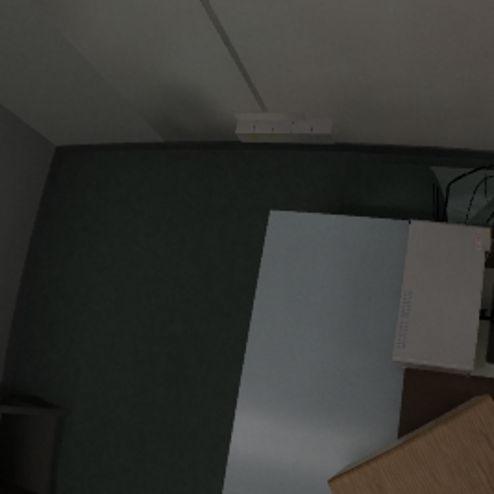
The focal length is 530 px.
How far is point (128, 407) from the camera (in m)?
2.418
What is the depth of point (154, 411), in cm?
238.3
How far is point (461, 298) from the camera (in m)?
1.279
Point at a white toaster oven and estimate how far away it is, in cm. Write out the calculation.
Location: (428, 313)
Endpoints: (460, 373), (477, 225)
Apparent size = √((477 − 460)² + (373 − 225)²) = 149 px
Actual size ≈ 37.8 cm
Depth = focal length × actual size ÷ apparent size = 530 × 37.8 ÷ 149 = 134.5 cm
